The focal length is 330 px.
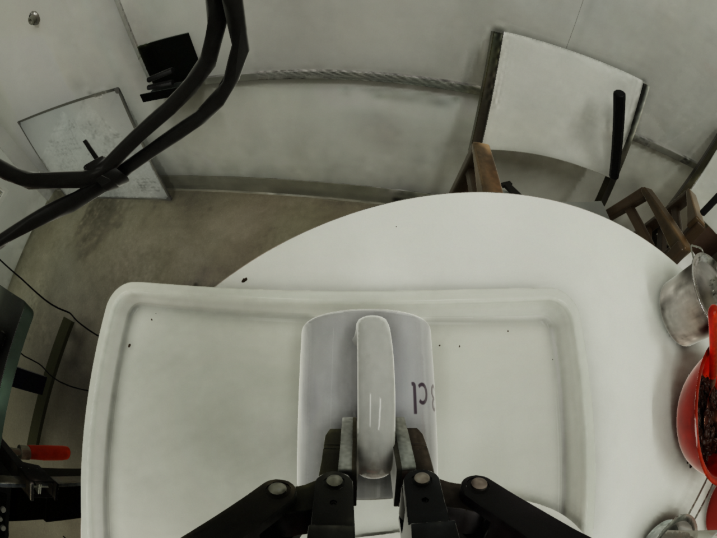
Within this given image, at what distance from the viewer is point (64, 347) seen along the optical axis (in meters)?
0.92

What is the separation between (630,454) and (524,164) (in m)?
0.93

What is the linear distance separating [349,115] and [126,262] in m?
1.07

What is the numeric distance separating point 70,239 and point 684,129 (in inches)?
101.66

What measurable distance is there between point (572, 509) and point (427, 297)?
22.8 cm

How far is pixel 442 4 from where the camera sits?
543 millimetres

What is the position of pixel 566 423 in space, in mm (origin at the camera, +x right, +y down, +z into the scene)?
(179, 133, 220)

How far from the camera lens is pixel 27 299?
105.6cm

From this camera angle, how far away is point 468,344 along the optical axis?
0.866ft

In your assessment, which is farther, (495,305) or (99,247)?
(99,247)

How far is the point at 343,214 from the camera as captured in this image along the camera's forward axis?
3.987 feet

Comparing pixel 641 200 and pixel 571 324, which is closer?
pixel 571 324

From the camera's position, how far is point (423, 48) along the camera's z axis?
2.155 ft

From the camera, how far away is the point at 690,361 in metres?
0.24

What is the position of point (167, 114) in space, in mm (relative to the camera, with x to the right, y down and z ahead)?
(-51, -41, 69)

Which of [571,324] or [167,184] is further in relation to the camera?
[167,184]

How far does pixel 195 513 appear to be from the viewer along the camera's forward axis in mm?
196
